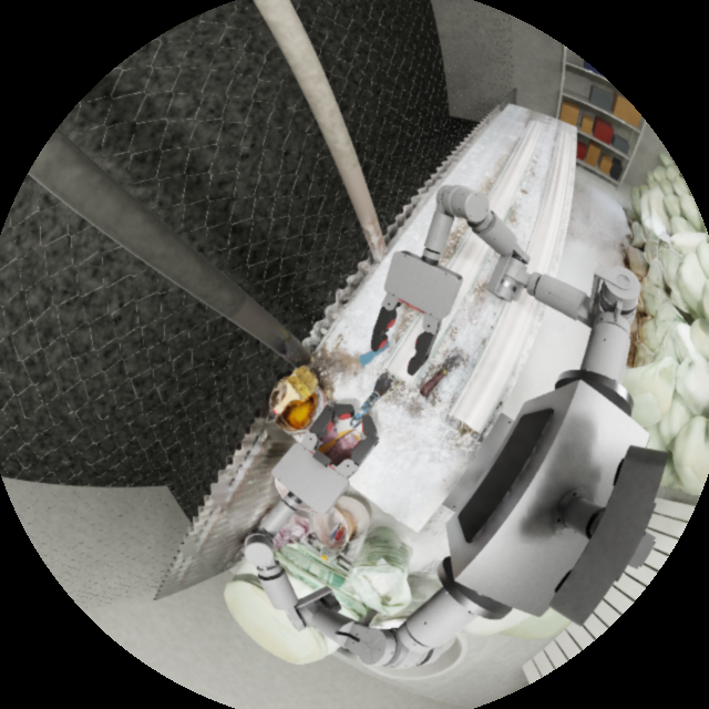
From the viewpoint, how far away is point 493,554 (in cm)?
22.4

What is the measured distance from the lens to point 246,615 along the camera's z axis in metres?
0.707

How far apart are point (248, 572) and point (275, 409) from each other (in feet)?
3.338

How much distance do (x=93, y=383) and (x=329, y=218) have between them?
232.3 cm

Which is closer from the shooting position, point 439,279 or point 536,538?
point 536,538

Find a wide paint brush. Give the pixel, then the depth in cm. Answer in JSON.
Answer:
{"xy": [305, 383], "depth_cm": 79.6}

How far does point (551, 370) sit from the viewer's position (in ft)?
4.510

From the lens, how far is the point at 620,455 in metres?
0.201

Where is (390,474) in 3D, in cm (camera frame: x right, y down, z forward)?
(11.1, 36.9, 72.8)

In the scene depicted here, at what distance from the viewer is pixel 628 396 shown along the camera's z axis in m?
0.229

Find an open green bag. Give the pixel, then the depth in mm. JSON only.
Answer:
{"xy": [392, 562], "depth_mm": 928}

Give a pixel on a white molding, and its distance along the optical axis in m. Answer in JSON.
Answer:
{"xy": [476, 404], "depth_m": 0.689}

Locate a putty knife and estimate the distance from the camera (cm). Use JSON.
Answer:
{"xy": [387, 380], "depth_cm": 72.2}

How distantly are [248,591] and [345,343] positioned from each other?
1230mm

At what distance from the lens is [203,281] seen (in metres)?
0.415

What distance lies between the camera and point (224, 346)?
6.350 ft

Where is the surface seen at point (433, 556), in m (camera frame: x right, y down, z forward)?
(0.506, 1.291, 1.236)

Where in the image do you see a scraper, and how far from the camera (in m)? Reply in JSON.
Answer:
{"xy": [455, 358], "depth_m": 0.772}

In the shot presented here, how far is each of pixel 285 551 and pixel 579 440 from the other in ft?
5.198

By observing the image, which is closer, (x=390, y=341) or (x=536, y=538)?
(x=536, y=538)

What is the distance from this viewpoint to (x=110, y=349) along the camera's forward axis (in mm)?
1089
